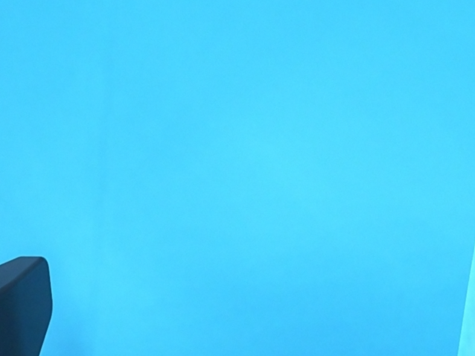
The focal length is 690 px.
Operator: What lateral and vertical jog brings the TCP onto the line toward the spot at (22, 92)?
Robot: left: 54 mm and up: 27 mm
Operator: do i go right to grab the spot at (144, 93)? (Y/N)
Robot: N
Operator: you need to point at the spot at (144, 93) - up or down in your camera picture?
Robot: up
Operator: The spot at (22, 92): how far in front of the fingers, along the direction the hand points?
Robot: 26 mm
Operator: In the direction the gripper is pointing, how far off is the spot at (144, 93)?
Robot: 6 mm
